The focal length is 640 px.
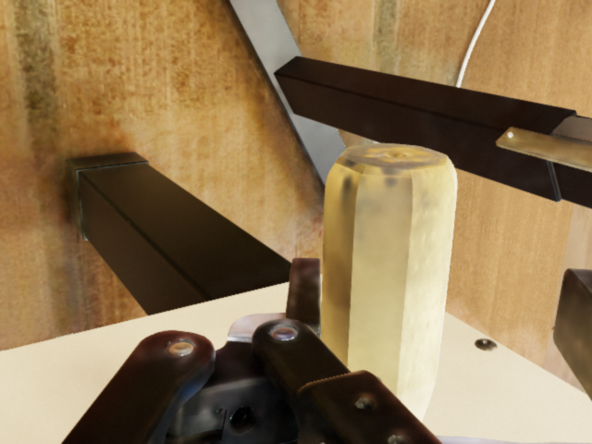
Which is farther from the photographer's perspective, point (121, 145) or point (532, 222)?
point (532, 222)

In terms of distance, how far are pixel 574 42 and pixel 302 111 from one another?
78.7cm

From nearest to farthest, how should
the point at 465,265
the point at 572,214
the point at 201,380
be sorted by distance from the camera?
1. the point at 201,380
2. the point at 465,265
3. the point at 572,214

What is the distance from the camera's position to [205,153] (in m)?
1.04

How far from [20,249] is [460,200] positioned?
0.89 m

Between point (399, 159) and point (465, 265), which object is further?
point (465, 265)

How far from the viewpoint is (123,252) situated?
0.74 m

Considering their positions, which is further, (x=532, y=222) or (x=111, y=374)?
(x=532, y=222)

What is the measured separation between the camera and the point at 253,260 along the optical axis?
0.60 meters

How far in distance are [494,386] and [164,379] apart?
30.5 cm

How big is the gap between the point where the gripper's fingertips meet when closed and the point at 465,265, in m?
1.35

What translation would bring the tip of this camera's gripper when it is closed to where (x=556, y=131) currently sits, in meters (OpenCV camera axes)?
(0.146, -0.081, 0.277)

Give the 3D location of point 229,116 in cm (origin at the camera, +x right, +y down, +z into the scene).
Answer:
(-10.7, -17.2, 104.2)

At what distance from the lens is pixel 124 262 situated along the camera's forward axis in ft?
2.44

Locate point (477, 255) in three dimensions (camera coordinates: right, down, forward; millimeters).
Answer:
(422, 78, 1481)

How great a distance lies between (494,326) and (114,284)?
3.243 feet

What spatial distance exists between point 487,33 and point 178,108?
0.67 m

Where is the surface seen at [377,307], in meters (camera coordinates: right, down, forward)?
(0.021, 0.022, 0.168)

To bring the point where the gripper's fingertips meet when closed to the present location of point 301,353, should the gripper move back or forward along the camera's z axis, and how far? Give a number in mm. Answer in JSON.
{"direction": "back", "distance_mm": 58}

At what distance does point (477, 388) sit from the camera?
367 mm

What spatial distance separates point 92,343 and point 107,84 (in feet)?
1.99

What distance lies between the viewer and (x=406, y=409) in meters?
0.09

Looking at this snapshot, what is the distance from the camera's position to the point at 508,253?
1540mm

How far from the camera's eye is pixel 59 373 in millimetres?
374

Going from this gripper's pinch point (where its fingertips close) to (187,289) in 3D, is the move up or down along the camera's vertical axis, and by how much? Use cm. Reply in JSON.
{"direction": "down", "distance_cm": 4.1}

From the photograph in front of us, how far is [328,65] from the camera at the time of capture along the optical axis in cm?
92.0

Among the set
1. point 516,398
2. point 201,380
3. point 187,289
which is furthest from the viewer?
point 187,289
